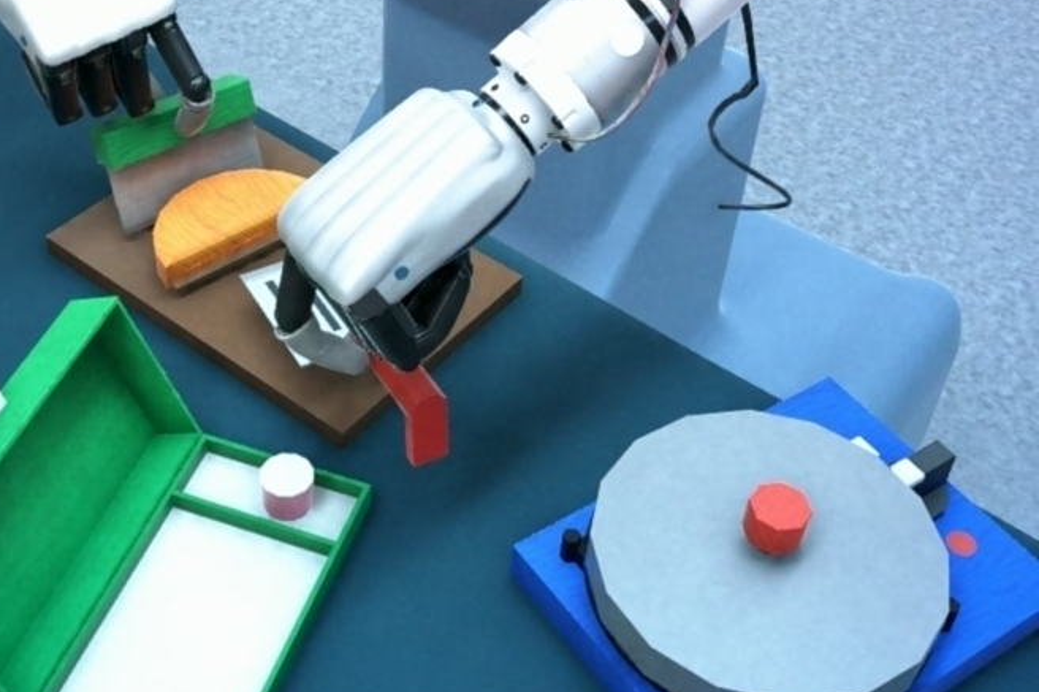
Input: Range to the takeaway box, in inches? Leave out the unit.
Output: 28.6
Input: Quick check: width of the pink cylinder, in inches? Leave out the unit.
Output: 1.0
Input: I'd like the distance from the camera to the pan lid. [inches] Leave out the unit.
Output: 26.4
